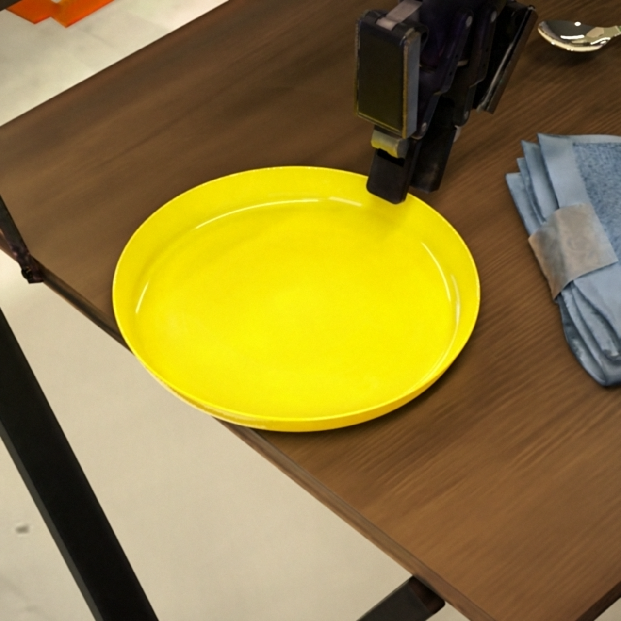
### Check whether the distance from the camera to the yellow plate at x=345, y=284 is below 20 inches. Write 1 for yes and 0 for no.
0

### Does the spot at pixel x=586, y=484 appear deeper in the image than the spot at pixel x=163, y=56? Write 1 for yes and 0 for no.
0

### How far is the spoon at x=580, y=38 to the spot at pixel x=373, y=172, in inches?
Roughly 8.4 inches.

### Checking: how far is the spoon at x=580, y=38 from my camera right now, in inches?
The depth is 45.6 inches.

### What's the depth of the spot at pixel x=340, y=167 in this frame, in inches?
The depth is 42.7 inches.

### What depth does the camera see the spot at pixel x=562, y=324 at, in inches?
The camera is 39.2 inches from the spot at pixel x=562, y=324.

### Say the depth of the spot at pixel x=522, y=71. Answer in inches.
45.1 inches.

